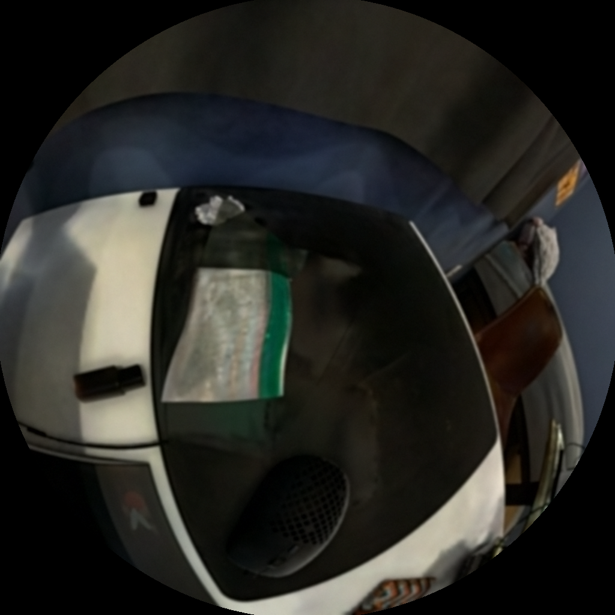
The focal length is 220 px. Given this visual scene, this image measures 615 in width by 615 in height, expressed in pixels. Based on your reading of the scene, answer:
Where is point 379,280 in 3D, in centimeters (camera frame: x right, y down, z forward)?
(8.8, -3.2, 24.9)

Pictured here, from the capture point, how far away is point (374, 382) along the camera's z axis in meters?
0.181

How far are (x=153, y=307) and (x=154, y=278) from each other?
0.032 metres

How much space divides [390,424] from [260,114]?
38.3cm

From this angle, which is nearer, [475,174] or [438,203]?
[475,174]

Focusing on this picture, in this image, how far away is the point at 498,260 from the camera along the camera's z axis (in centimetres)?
100.9

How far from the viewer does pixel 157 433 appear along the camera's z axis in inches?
4.09

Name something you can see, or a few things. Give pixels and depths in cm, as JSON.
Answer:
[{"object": "small black stick", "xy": [124, 379], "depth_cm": 10.3}]

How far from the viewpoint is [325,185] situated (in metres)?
0.349

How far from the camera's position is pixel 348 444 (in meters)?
0.146

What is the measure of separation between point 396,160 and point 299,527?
51.6 centimetres

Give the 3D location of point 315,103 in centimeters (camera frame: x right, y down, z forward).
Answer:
(0.7, -18.3, 13.1)

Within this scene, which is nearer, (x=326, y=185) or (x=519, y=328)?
(x=326, y=185)

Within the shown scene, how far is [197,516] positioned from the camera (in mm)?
82

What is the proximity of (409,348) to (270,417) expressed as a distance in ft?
0.533

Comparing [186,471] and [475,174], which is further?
[475,174]

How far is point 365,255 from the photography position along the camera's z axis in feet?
0.862

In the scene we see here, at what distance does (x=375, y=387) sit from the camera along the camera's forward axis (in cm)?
17.9
